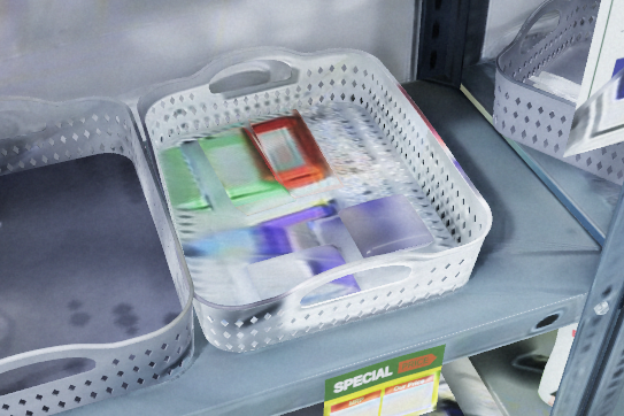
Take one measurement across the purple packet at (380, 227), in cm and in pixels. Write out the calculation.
Actual size: about 6.7 cm
Endpoints: (350, 235), (420, 218)
Size in pixels = sqrt((420 - 350)^2 + (235 - 218)^2) = 72 px
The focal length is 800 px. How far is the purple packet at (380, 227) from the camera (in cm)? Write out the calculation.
Depth = focal length * actual size / size in pixels = 800 * 6.7 / 72 = 74.4 cm
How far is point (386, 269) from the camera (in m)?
0.720
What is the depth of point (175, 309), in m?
0.692
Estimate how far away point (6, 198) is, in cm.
80.9
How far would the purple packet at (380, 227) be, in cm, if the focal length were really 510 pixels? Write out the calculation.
Depth = focal length * actual size / size in pixels = 510 * 6.7 / 72 = 47.5 cm
